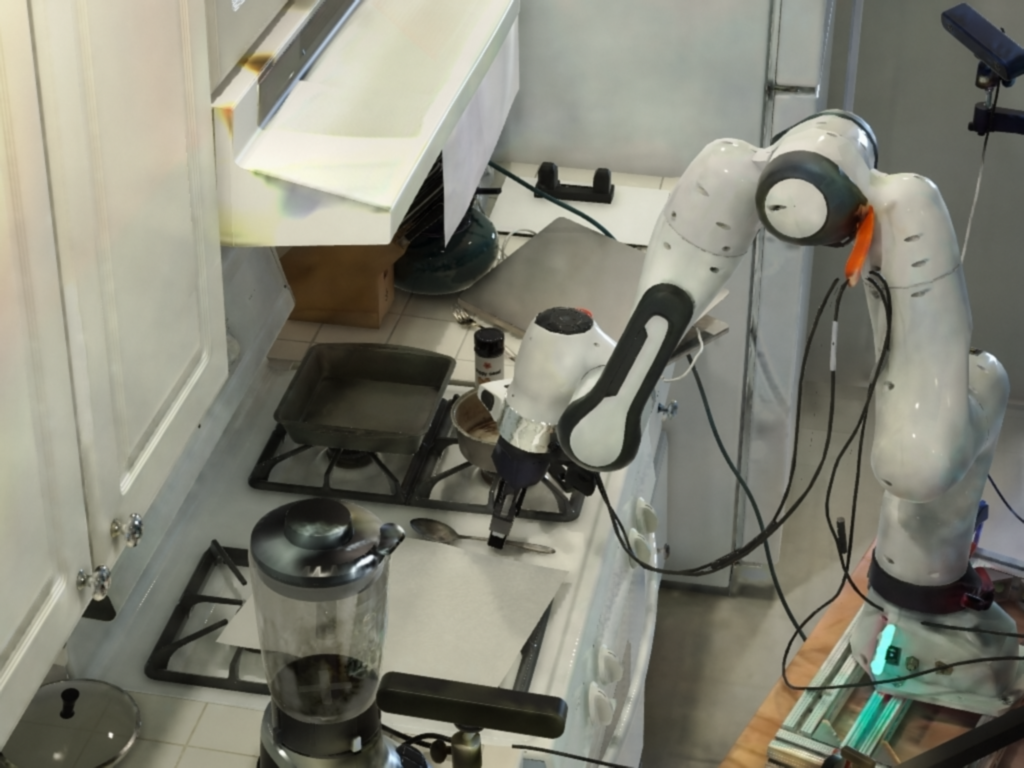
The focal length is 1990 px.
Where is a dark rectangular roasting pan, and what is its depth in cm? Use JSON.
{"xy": [332, 387], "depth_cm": 288.3}
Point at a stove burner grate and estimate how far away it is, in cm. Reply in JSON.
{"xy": [416, 495], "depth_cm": 268.0}
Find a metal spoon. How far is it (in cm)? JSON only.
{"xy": [443, 535], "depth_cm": 261.6}
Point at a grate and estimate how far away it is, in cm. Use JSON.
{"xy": [278, 435], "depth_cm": 281.8}
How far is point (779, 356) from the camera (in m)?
3.699
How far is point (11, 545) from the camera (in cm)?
153.7
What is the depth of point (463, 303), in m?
3.112
